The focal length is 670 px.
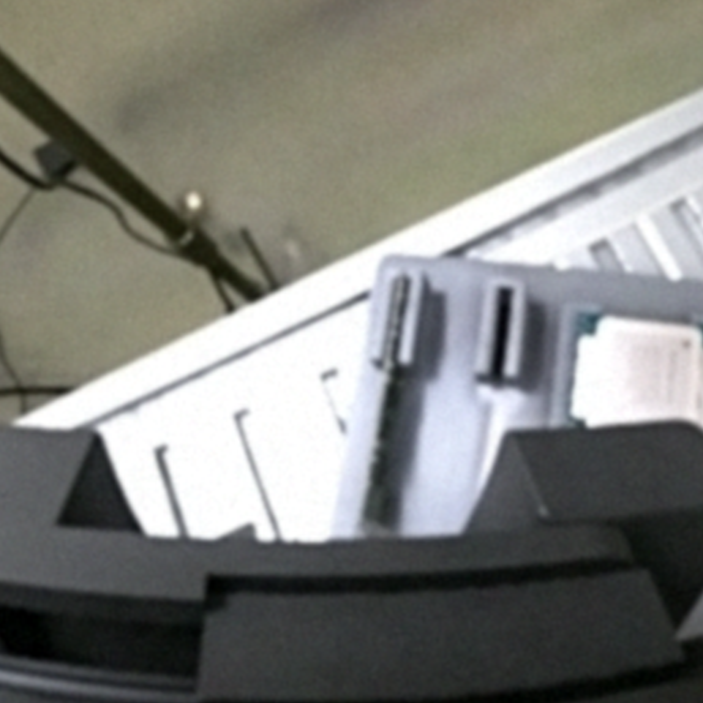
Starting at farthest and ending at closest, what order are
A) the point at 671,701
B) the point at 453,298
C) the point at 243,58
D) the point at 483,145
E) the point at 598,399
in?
the point at 243,58 → the point at 483,145 → the point at 453,298 → the point at 598,399 → the point at 671,701

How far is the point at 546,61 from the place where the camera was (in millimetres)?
1091

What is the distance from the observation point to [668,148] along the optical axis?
0.853ft

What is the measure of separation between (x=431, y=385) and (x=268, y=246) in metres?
0.92

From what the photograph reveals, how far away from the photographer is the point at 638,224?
0.808ft

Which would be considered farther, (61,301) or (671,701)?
(61,301)

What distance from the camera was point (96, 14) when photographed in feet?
4.58

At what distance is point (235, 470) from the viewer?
10.29 inches

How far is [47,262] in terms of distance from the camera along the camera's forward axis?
1242 millimetres

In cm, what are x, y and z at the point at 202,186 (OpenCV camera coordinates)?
(-27.7, -30.4, 119.3)

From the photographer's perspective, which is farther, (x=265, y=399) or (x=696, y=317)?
(x=265, y=399)

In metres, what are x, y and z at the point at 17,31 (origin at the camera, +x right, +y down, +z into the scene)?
(-0.888, -0.829, 1.465)

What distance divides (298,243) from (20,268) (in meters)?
0.61

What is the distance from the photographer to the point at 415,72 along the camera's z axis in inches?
45.12

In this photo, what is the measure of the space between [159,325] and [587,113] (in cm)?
83.7

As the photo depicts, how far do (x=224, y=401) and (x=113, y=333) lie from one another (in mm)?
975

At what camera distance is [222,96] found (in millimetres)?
1235
